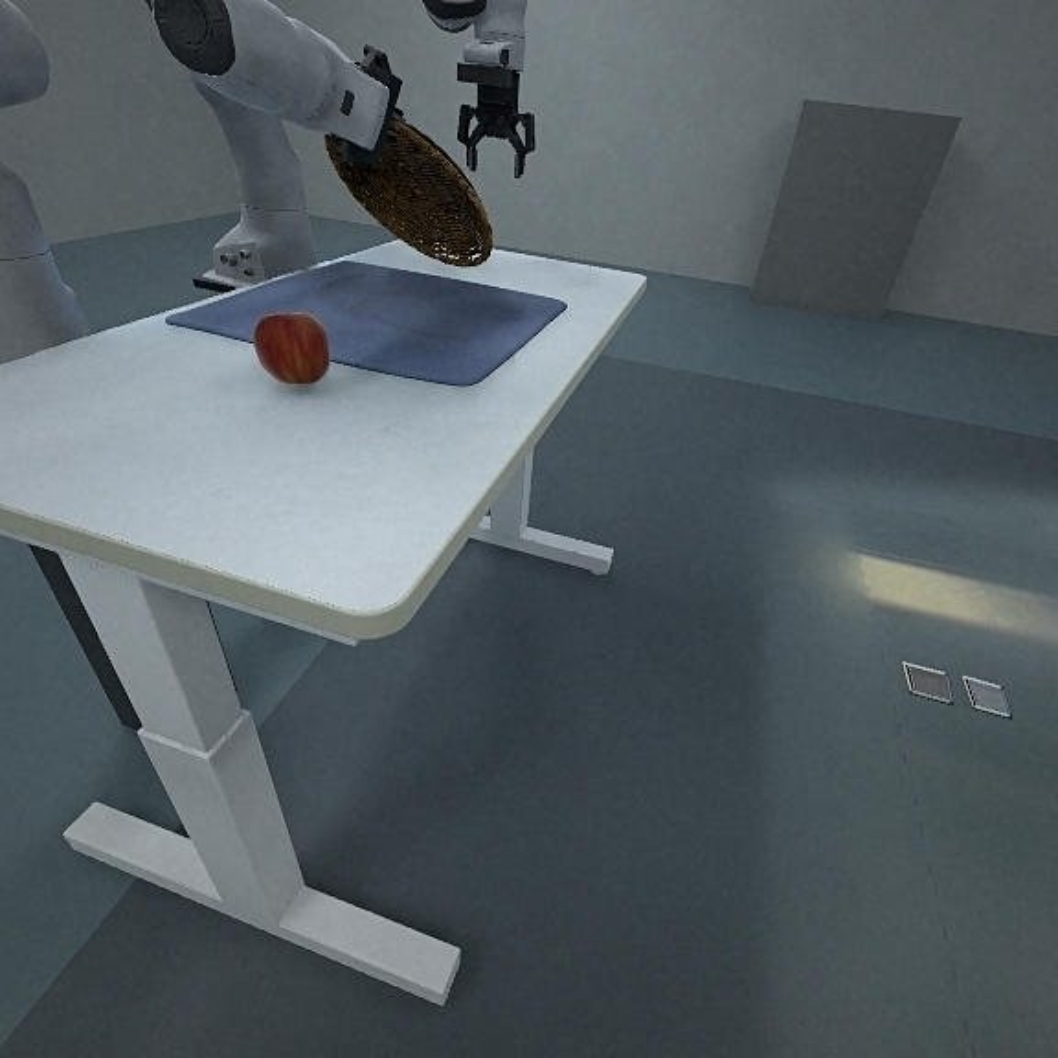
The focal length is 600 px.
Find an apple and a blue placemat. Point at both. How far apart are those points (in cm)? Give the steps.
Apple: at (283, 359), depth ≈ 60.2 cm
Blue placemat: at (366, 309), depth ≈ 87.2 cm
Gap in the image plane ≈ 14.9 cm
Depth gap = 87.2 − 60.2 = 27.0 cm
Distance = √(gap in the image plane² + depth gap²) = √(14.9² + 27.0²) = 30.8 cm
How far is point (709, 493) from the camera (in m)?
2.073
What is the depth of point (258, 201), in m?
1.045
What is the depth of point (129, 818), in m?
0.949
